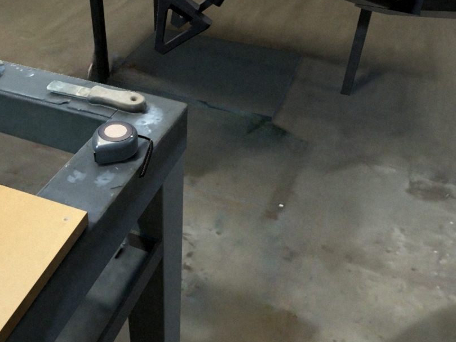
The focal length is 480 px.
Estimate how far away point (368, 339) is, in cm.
146.1
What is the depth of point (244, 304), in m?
1.561
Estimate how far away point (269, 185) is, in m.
2.013
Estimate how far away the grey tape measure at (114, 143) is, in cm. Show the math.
Actual span ~ 8.9 cm
Edge pixels: (92, 136), (151, 156)
Span in pixels = sqrt((151 - 92)**2 + (156 - 136)**2) = 62 px
Depth = focal length * actual span / span in pixels = 480 * 8.9 / 62 = 68.9 cm
